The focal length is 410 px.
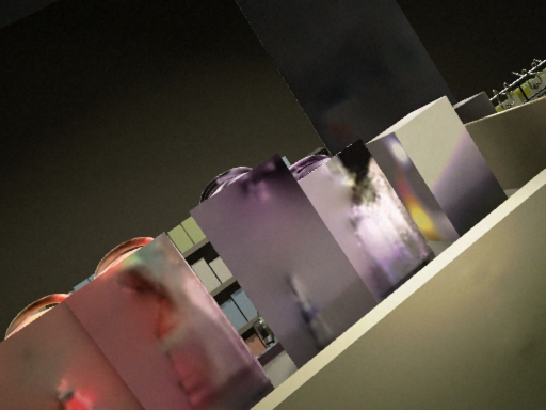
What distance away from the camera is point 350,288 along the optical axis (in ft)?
1.322

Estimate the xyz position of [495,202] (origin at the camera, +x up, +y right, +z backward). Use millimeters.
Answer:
(3, 249, -455)

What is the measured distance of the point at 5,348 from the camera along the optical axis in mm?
347

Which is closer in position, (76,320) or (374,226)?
(76,320)

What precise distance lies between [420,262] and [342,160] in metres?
0.133

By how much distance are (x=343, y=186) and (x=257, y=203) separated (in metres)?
0.090

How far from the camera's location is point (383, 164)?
0.491m

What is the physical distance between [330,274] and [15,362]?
28.9 cm

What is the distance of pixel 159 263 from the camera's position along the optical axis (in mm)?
372

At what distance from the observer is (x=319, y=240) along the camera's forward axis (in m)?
0.398

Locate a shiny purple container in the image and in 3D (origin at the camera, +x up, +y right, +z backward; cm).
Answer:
[376,209], at (-0.5, 10.6, -41.3)

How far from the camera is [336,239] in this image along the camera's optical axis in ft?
1.322

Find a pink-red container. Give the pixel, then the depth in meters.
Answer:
[182,344], 0.372 meters

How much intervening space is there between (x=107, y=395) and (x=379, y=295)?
0.889ft

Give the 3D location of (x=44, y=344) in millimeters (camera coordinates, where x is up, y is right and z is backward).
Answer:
(-121, -199, -354)

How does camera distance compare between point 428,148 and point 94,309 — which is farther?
point 428,148

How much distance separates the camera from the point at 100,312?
35.8 centimetres

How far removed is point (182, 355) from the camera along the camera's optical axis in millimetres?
372
